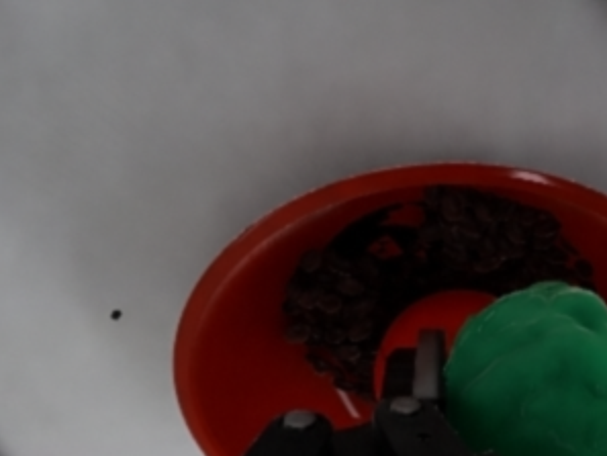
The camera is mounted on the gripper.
Give the depth of the spot at <393, 225> relative to the camera. In millimetres, please. Answer in a sentence.
From the lens, the spot at <393, 225> is about 220 mm away.
closest to cam between the spot at <305, 365> and the spot at <509, 56>? Answer in a sentence.
From the camera's viewpoint, the closer of the spot at <305, 365> and the spot at <509, 56> is the spot at <509, 56>.
How far off is the loose coffee beans at <456, 234> from whoever took this picture? In millimetres, please. Answer in a sentence.
The z-distance from the camera to the loose coffee beans at <456, 234> is 213 mm.
If you stretched a string from the spot at <260, 207> straight to the loose coffee beans at <456, 234>, how long would it be? In millimetres, please. Answer in a sentence.
The Euclidean distance from the spot at <260, 207> to the loose coffee beans at <456, 234> measures 67 mm.
how much further is the spot at <260, 207> than the spot at <575, 29> from the cam
In millimetres, please. Answer in a sentence.
Subtracting the depth of the spot at <575, 29> from that of the spot at <260, 207> gives 48 mm.
What is the distance between the camera and the spot at <501, 391>? In millimetres, please. Answer in a sentence.
From where the picture was taken, the spot at <501, 391> is about 117 mm away.
How far is the spot at <172, 146> from me, looking through this camera? In millimetres, please. Answer in a sentence.
Relative to the camera, the spot at <172, 146> sits at a depth of 226 mm.
Taking depth into account, what's the distance between the spot at <172, 146> and the spot at <501, 391>? In millimetres, please. Answer in a sentence.
The direct distance between the spot at <172, 146> and the spot at <501, 391> works out to 144 mm.
